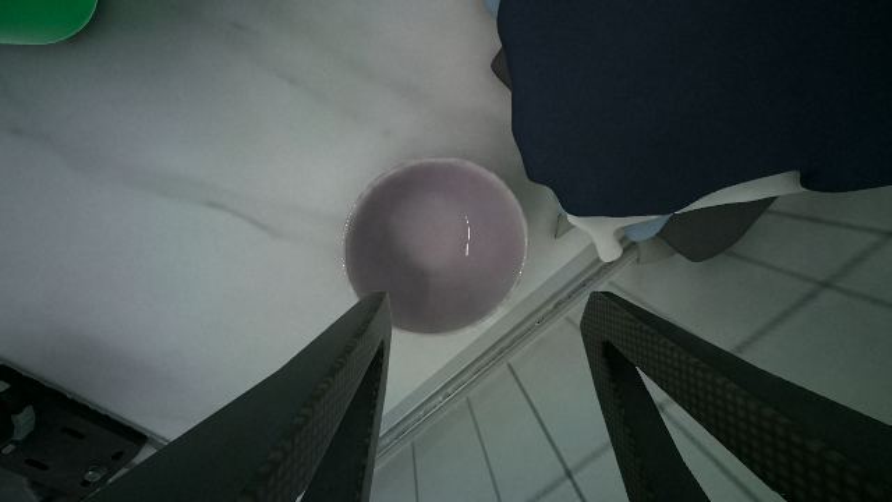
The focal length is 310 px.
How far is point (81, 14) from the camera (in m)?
0.155
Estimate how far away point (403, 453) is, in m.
0.356
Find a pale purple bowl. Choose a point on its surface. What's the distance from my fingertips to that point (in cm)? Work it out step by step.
Where the fingertips would meet: at (488, 310), depth ≈ 8.3 cm
Pale purple bowl: at (464, 269), depth ≈ 24.3 cm
Forward = object depth - fingertip depth = 24.3 - 8.3 = 16.0 cm
Right of the fingertips ≈ 0.4 cm
Down from the fingertips ≈ -0.1 cm
Total distance = sqrt(forward^2 + right^2 + down^2) = sqrt(16.0^2 + 0.4^2 + (-0.1)^2) = 16.0 cm
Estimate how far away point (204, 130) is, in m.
0.193
